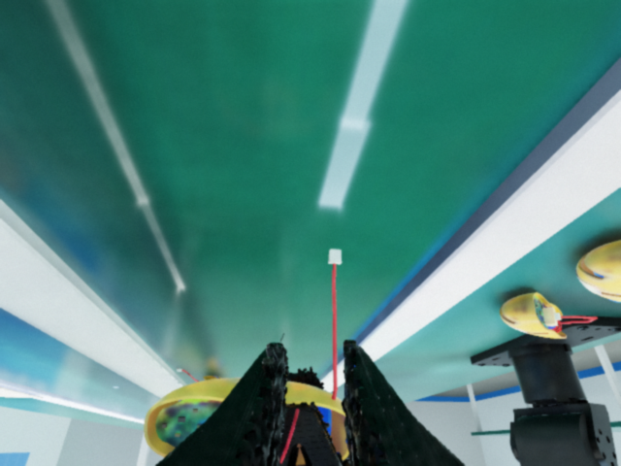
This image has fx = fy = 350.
[INFO] the yellow shell at x=514, y=313 z distance from camera (centimeters): 28.7
[INFO] camera range to pixel x=163, y=443 (centimeters): 15.3
[INFO] range to pixel x=533, y=318 (centimeters): 27.6
[INFO] distance from camera to the white rail at x=498, y=224 (centimeters): 20.3
[INFO] true distance the white rail at x=498, y=224 to the yellow shell at x=514, y=313 (centimeters): 12.5
